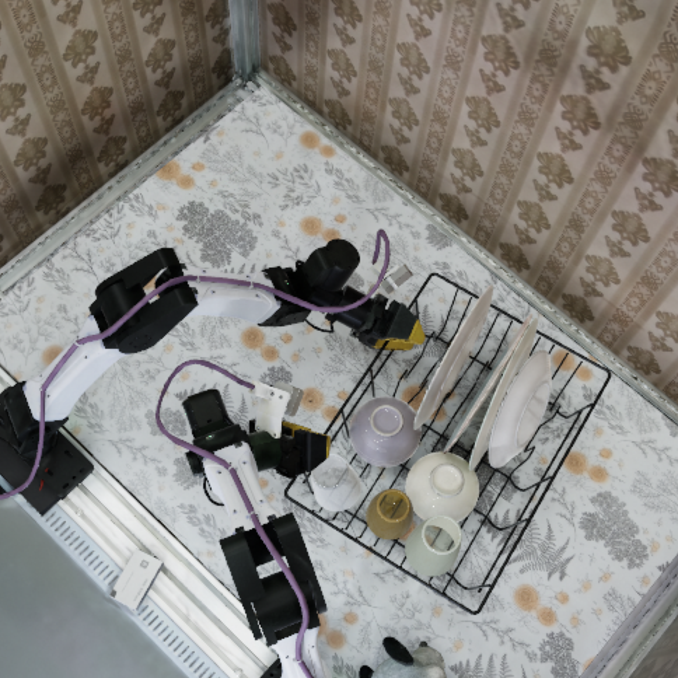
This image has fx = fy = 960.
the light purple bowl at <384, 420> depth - 150 centimeters.
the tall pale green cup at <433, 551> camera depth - 137 centimeters.
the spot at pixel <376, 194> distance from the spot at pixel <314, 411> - 43 centimeters.
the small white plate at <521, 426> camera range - 147 centimeters.
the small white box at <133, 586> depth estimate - 145 centimeters.
